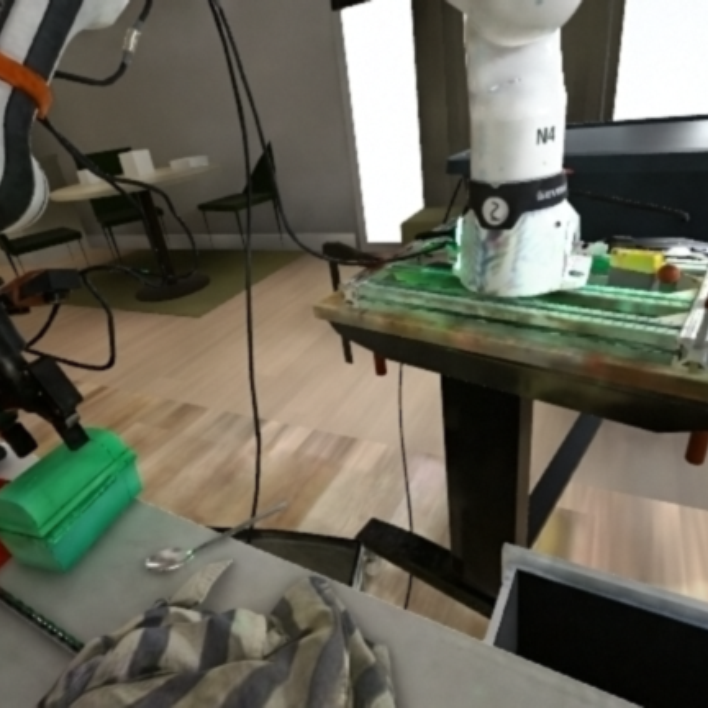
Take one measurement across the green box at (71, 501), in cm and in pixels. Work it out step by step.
Actual span ≈ 10.9 cm
Edges: (33, 463), (102, 532)
Span in pixels = √((102 − 33)² + (532 − 463)²) = 98 px
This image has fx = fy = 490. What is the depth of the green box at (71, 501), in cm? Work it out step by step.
Depth = focal length × actual span ÷ span in pixels = 490 × 10.9 ÷ 98 = 54.5 cm
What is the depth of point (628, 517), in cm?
123.0
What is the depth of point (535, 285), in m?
0.623
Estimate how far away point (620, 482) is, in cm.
133.3
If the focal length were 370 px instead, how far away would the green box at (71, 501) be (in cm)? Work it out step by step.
Depth = focal length × actual span ÷ span in pixels = 370 × 10.9 ÷ 98 = 41.2 cm
